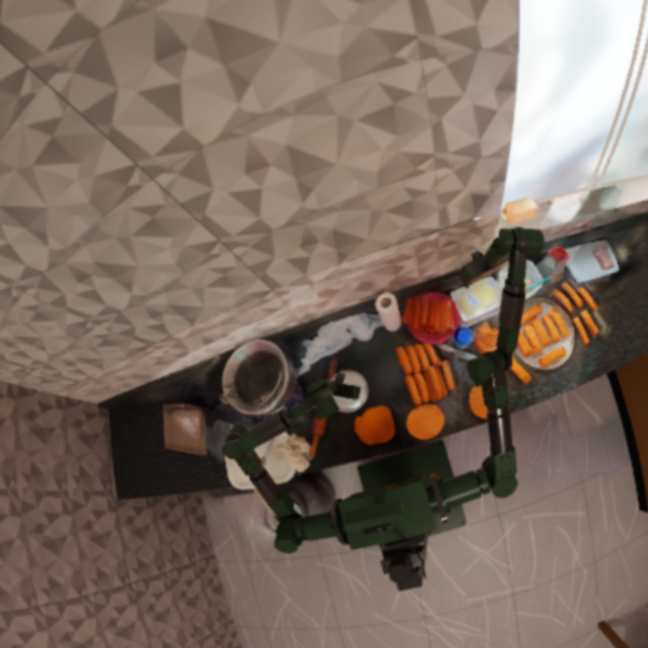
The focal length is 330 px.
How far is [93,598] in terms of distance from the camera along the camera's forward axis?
100.6cm

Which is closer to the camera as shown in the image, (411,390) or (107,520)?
(411,390)

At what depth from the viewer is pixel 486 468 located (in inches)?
35.53

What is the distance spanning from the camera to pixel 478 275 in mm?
769

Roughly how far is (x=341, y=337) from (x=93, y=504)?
1654 millimetres

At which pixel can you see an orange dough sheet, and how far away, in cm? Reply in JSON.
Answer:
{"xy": [371, 422], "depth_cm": 124.8}

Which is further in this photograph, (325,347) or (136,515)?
(136,515)

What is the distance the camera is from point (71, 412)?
1.476 meters

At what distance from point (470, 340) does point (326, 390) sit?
60.3 centimetres

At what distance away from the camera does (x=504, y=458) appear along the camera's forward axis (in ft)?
2.556

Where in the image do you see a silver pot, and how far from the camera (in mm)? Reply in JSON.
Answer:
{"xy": [262, 380], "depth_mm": 1377}

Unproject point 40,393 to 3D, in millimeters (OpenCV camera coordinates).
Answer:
(-1537, 338, 1314)

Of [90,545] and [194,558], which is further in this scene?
[194,558]

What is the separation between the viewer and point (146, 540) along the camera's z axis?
1.564 metres

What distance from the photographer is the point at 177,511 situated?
194.3 cm

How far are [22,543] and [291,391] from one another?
1.543 m

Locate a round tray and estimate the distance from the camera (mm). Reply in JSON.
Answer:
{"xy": [533, 363], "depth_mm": 1120}

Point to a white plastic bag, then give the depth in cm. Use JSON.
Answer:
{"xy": [343, 328], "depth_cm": 137.8}

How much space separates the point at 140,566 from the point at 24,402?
1.181 m

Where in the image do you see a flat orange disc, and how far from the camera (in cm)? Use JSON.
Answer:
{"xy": [419, 424], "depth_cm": 118.9}

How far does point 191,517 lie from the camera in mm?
2034

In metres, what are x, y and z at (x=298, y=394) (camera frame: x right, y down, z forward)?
(-0.105, 0.295, 1.364)
